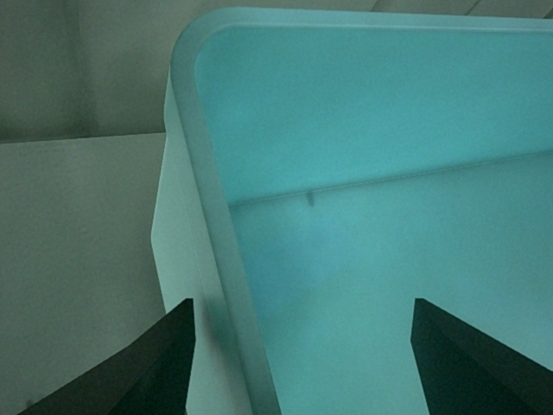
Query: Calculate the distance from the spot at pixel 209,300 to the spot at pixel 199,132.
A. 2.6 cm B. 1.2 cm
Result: A
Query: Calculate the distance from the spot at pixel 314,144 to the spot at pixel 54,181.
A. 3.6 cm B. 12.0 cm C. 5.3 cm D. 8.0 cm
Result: B
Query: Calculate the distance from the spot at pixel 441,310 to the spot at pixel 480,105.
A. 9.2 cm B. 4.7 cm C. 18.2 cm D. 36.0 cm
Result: A
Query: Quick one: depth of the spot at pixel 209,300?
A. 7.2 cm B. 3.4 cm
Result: A
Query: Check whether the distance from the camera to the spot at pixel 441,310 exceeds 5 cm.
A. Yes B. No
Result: A
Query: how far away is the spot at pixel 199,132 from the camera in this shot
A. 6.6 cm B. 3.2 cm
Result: A
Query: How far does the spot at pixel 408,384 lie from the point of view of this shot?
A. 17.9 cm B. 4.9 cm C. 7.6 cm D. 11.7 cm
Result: A
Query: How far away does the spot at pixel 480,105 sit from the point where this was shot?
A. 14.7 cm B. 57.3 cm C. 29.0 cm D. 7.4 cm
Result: A
